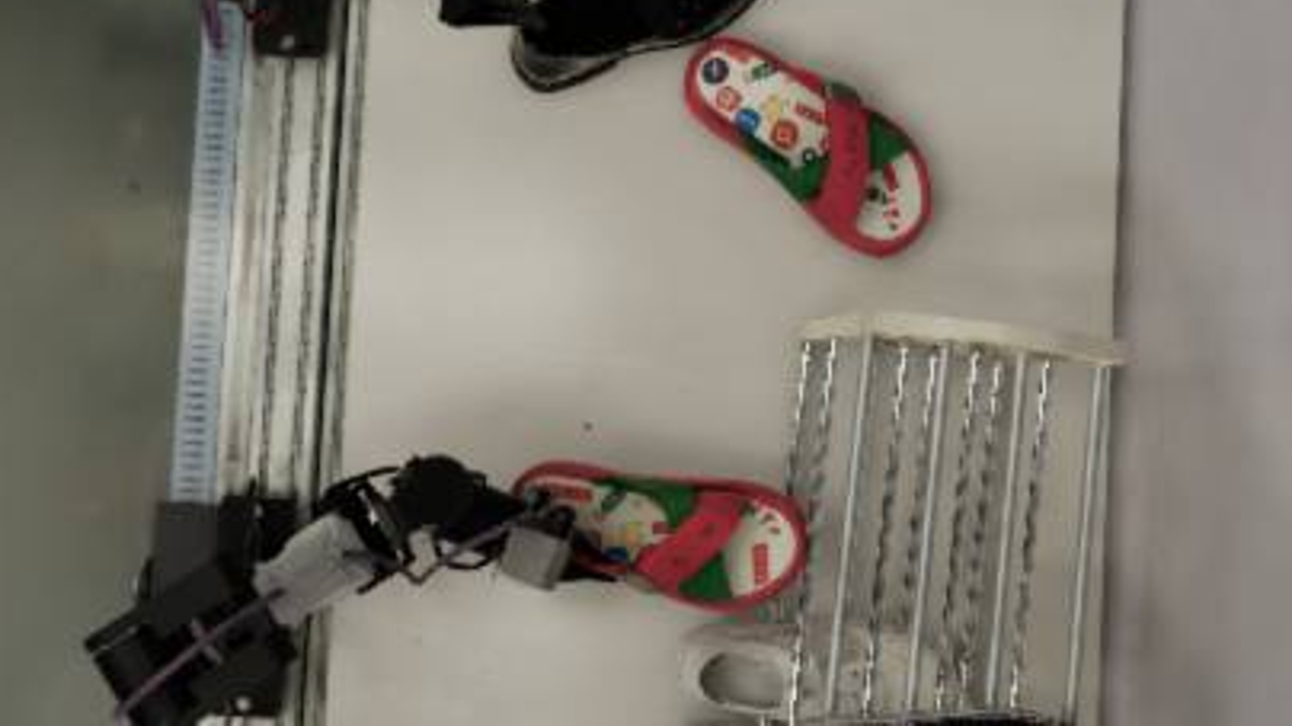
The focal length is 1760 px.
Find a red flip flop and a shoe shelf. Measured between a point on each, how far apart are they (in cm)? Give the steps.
Red flip flop: at (884, 199), depth ≈ 160.7 cm
Shoe shelf: at (1015, 337), depth ≈ 120.2 cm
Gap in the image plane ≈ 10.9 cm
Depth gap = 160.7 - 120.2 = 40.5 cm
Straight-line distance = sqrt(gap in the image plane^2 + depth gap^2) = sqrt(10.9^2 + 40.5^2) = 41.9 cm
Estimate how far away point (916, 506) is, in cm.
159.1
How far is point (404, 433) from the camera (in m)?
1.651
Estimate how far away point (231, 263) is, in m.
1.664
